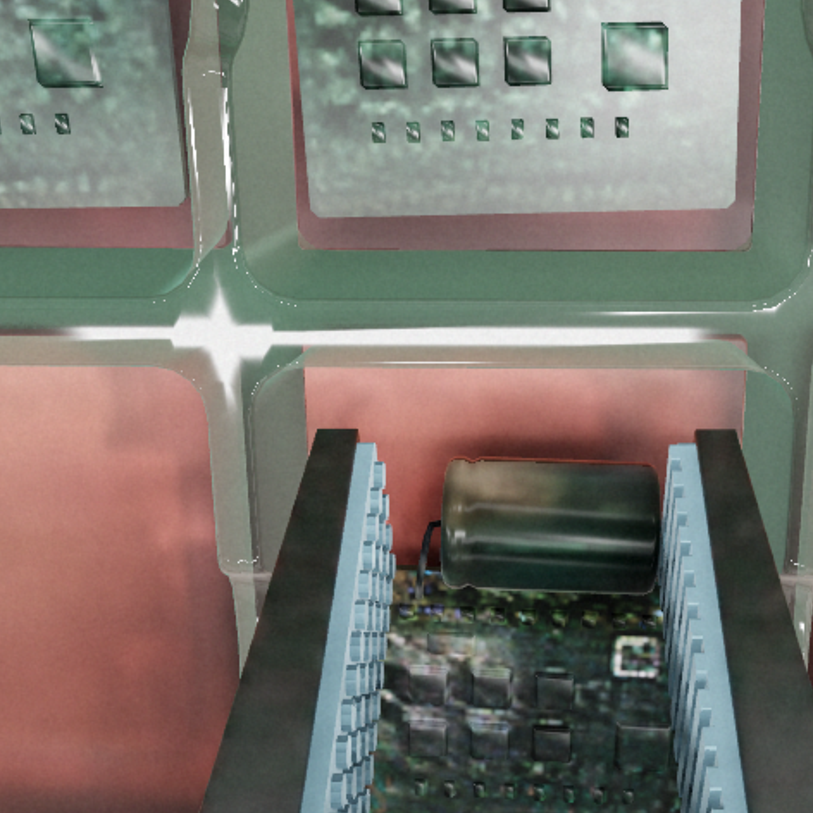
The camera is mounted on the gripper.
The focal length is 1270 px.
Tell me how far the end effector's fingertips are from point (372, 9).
Approx. 62 millimetres
